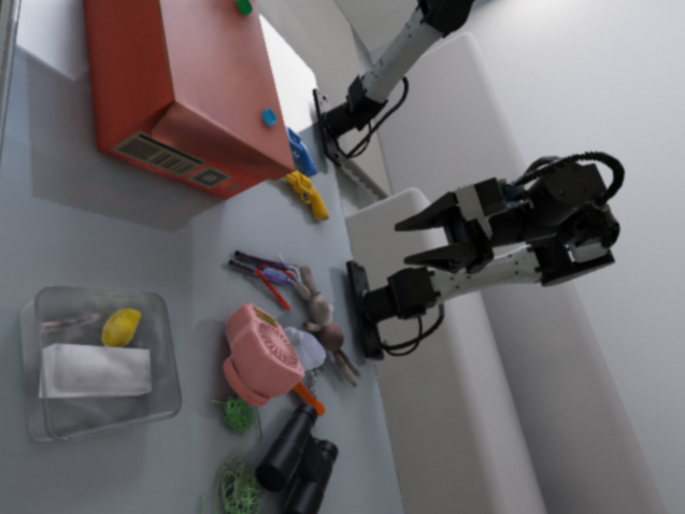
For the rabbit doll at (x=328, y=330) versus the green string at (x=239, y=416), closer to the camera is the green string.
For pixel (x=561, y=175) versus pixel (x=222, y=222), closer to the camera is pixel (x=561, y=175).
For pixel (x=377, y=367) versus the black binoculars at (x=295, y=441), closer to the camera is the black binoculars at (x=295, y=441).
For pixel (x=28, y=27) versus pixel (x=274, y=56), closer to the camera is pixel (x=28, y=27).
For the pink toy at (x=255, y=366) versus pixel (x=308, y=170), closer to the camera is the pink toy at (x=255, y=366).
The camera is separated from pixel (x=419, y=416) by 165.5 centimeters.
